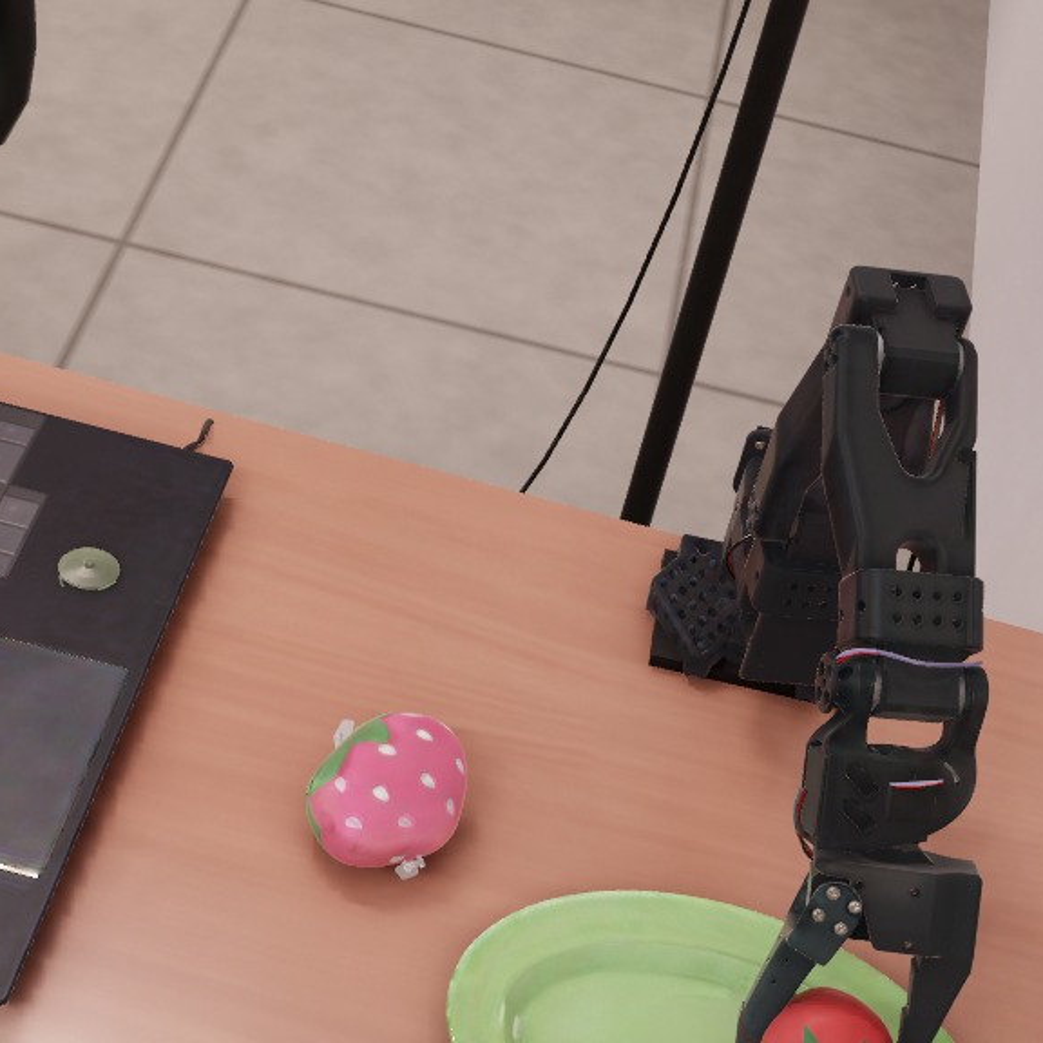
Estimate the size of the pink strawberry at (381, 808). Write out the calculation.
Real span ~ 7.0 cm
Opposite edges: (366, 867), (407, 713)
Apparent span = sqrt((407 - 366)**2 + (867 - 713)**2) = 159 px
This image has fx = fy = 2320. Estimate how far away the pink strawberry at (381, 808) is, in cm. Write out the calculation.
Depth = focal length * real span / apparent span = 2320 * 7.0 / 159 = 102.1 cm
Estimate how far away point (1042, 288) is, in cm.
230.5
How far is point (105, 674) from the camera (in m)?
1.018
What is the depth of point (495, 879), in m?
1.000
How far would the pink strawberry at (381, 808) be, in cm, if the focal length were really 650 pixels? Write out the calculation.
Depth = focal length * real span / apparent span = 650 * 7.0 / 159 = 28.6 cm
